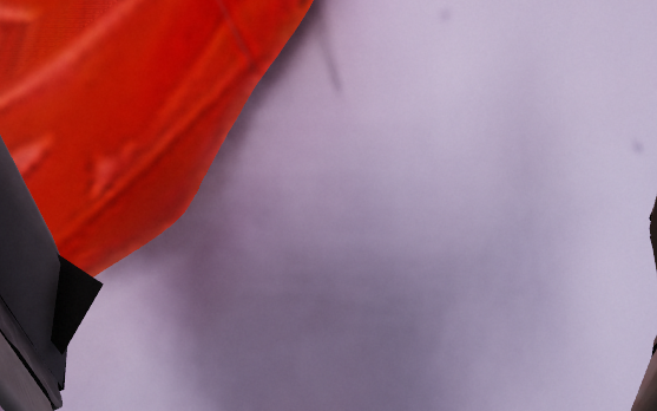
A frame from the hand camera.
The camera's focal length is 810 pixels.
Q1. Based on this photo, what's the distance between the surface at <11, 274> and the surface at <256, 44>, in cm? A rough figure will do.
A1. 12 cm

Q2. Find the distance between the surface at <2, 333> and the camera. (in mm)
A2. 101 mm

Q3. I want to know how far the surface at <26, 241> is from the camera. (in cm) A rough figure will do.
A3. 12 cm

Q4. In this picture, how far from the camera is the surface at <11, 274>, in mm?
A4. 110 mm

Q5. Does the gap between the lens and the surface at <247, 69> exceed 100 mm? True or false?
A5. True

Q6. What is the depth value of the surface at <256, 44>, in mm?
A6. 214 mm

